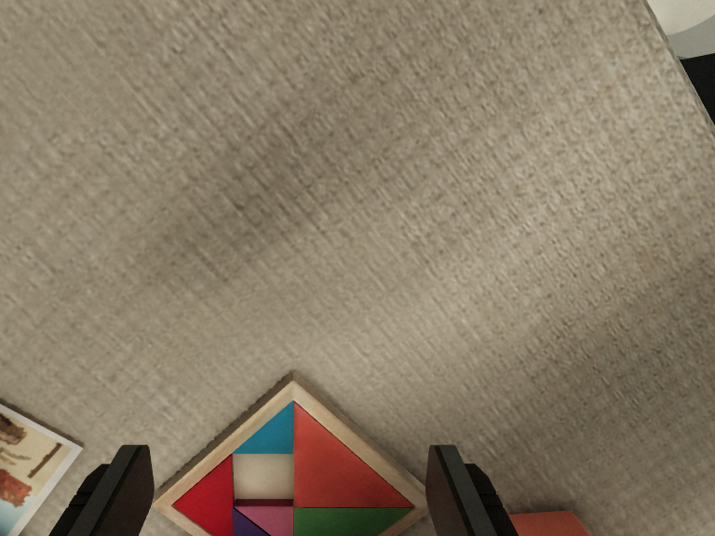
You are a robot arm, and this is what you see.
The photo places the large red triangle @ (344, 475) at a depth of 25.3 cm.
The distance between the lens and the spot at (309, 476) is 25.1 cm.
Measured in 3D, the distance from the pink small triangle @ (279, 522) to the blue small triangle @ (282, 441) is 5.8 cm.
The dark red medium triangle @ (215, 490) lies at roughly 24.7 cm from the camera.
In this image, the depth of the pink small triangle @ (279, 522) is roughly 25.8 cm.
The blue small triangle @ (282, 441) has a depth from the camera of 24.2 cm.
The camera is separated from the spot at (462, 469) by 12.3 cm.
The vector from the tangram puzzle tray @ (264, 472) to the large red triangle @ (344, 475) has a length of 4.8 cm.
